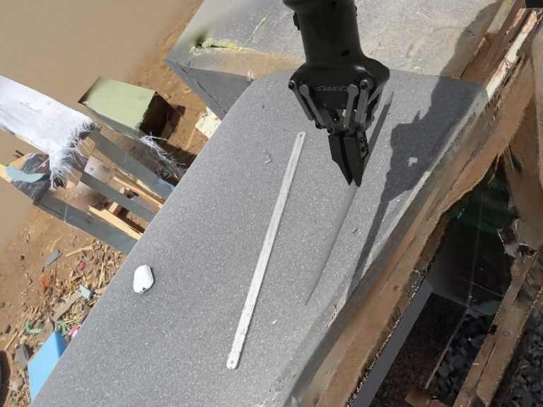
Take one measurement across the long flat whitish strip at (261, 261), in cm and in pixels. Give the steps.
Actual size ≈ 30.3 cm
Edge pixels: (230, 368), (301, 131)
Apparent size = √((301 − 230)² + (368 − 131)²) = 247 px
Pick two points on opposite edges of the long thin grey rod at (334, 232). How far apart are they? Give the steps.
Actual size ≈ 13.2 cm
Edge pixels: (305, 305), (355, 183)
Apparent size = √((355 − 305)² + (305 − 183)²) = 132 px
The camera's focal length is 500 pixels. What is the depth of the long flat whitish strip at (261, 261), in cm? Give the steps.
Depth = focal length × actual size / apparent size = 500 × 30.3 / 247 = 61.3 cm
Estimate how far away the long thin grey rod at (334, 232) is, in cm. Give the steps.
Depth = focal length × actual size / apparent size = 500 × 13.2 / 132 = 50.0 cm
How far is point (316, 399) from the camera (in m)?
0.541
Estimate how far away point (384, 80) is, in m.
0.428
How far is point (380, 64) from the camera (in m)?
0.430
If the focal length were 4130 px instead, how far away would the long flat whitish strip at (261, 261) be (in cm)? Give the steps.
Depth = focal length × actual size / apparent size = 4130 × 30.3 / 247 = 506.6 cm
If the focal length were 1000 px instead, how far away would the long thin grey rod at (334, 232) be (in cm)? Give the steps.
Depth = focal length × actual size / apparent size = 1000 × 13.2 / 132 = 100.0 cm
